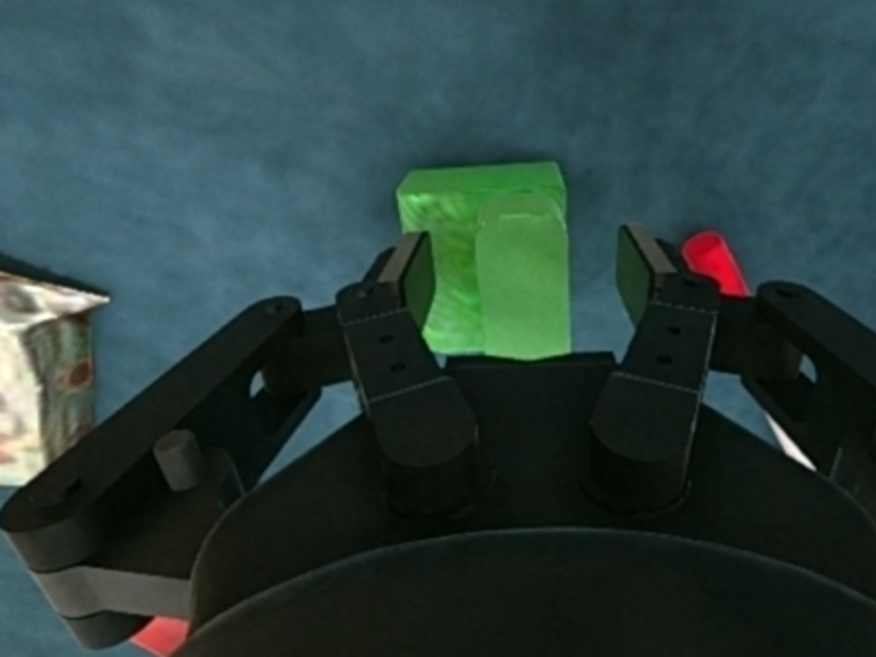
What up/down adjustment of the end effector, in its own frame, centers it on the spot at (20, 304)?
It's 0.038 m down.
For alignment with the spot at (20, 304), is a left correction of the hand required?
yes
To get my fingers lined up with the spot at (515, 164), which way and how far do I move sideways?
About 0.003 m to the left, I think.
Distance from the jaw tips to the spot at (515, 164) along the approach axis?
0.055 m along the approach axis.
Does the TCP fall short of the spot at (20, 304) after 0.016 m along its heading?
yes
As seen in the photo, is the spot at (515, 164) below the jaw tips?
No.
